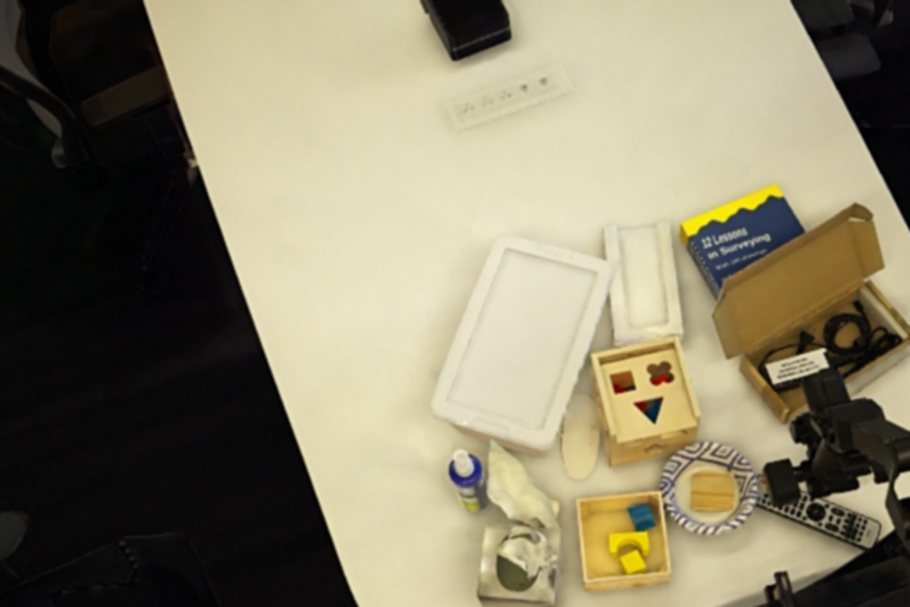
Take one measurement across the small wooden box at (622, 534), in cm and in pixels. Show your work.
True span ≈ 14.2 cm
Opposite edges: (619, 495), (628, 588)
Span in the image = sqrt((628 - 619)^2 + (588 - 495)^2) = 93 px
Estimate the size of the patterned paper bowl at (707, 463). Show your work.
True span ≈ 15.1 cm
Opposite edges: (674, 454), (743, 523)
Span in the image = sqrt((743 - 674)^2 + (523 - 454)^2) = 98 px
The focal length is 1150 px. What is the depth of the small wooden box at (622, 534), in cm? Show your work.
Distance from the camera = focal length * true span / span in the image = 1150 * 14.2 / 93 = 175.6 cm
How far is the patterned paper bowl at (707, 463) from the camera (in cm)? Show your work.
Distance from the camera = focal length * true span / span in the image = 1150 * 15.1 / 98 = 177.2 cm
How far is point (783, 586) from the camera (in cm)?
157.9
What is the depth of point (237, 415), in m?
2.743
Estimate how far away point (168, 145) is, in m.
2.424
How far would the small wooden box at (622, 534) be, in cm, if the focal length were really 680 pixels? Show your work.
Distance from the camera = focal length * true span / span in the image = 680 * 14.2 / 93 = 103.8 cm
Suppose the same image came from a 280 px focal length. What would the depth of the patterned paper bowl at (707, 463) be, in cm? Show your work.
Distance from the camera = focal length * true span / span in the image = 280 * 15.1 / 98 = 43.1 cm
